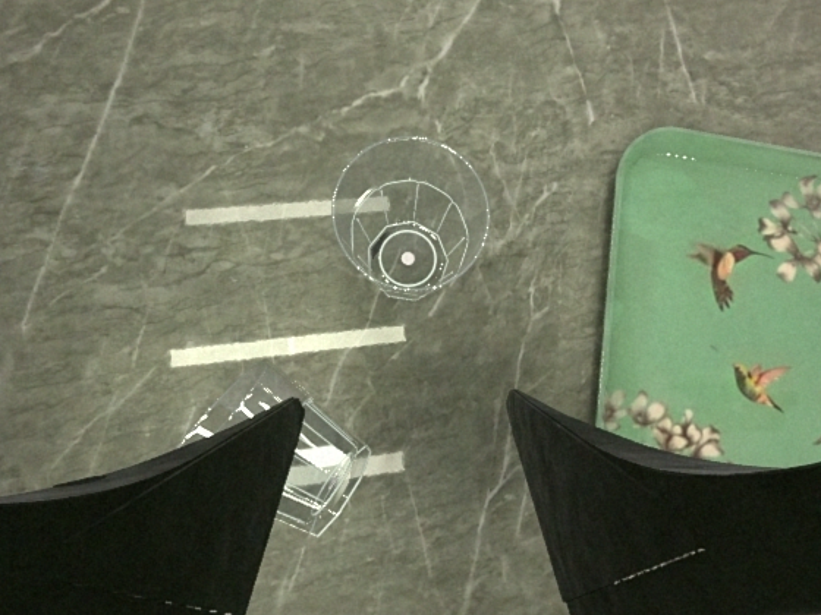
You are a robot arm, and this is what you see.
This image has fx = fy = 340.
<question>How far off is the clear glass seen at (424, 232) from the hand's fingertips?</question>
<answer>Approximately 0.161 metres.</answer>
<question>to reach the spot at pixel (167, 365) do the jaws go right? (Y/N)</question>
<answer>N</answer>
<question>how far the spot at pixel (104, 196) from gripper fingers</question>
<answer>The fingertips are 0.281 metres from the spot at pixel (104, 196).</answer>
<question>Side offset from my fingertips to the spot at pixel (120, 391)?</question>
<answer>From here, 0.208 metres left.</answer>
